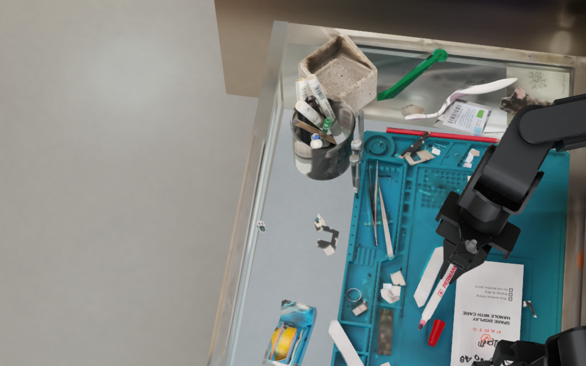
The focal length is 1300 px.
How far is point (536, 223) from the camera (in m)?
1.838
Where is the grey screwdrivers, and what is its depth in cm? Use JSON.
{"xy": [355, 163], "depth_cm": 176.8}
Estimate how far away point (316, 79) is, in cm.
181.1
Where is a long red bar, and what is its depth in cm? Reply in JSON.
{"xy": [440, 135], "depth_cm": 190.8}
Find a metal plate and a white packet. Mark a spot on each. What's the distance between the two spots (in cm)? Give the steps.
Metal plate: pixel (419, 155), depth ≈ 189.5 cm
White packet: pixel (477, 118), depth ≈ 192.6 cm
Gap in the image plane ≈ 10.5 cm
Depth gap = 192.6 − 189.5 = 3.1 cm
Distance = √(gap in the image plane² + depth gap²) = √(10.5² + 3.1²) = 10.9 cm
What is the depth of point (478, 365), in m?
1.532
